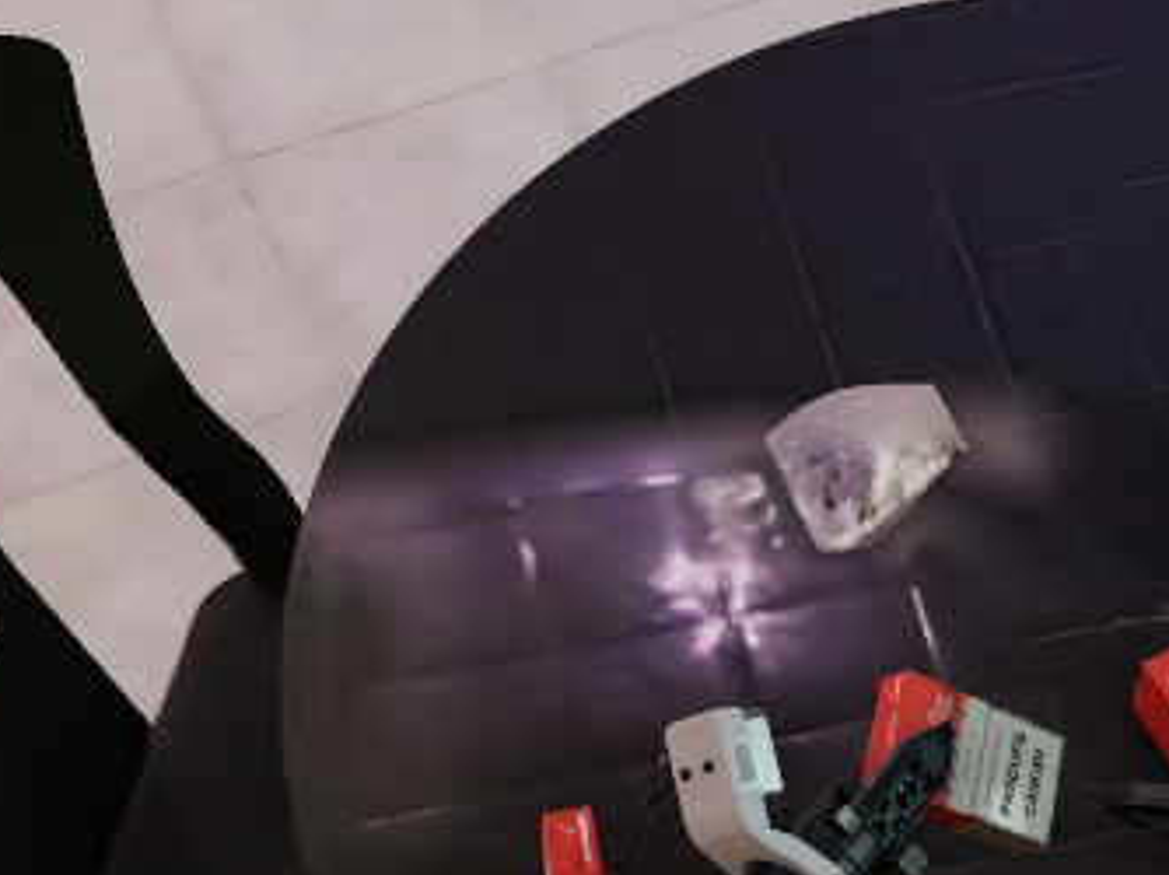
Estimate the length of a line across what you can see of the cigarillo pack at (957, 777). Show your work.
Actual size ≈ 5.9 cm
Edges: (939, 822), (989, 703)
Apparent size = √((989 - 939)² + (822 - 703)²) = 129 px
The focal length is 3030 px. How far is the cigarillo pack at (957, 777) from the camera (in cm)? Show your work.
Distance from the camera = focal length × actual size / apparent size = 3030 × 5.9 / 129 = 138.6 cm
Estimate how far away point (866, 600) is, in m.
1.598
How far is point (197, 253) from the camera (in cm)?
282.1
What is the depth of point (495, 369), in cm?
169.7
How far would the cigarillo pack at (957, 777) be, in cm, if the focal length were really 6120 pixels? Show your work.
Distance from the camera = focal length × actual size / apparent size = 6120 × 5.9 / 129 = 279.9 cm
